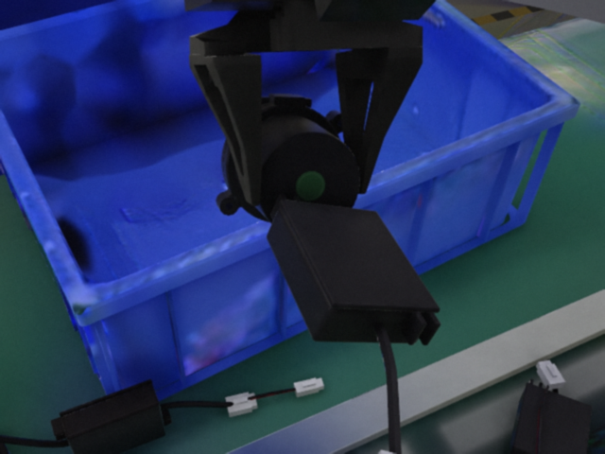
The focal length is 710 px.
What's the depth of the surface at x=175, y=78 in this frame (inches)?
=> 33 in
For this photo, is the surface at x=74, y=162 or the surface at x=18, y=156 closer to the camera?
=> the surface at x=18, y=156
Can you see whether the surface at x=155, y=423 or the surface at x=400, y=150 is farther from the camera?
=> the surface at x=400, y=150
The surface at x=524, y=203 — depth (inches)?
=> 30 in
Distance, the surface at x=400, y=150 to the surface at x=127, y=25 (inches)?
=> 13 in
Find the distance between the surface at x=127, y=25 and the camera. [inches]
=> 29 in
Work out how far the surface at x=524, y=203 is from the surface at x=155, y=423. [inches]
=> 17 in
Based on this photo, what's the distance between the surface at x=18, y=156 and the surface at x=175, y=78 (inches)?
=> 11 in
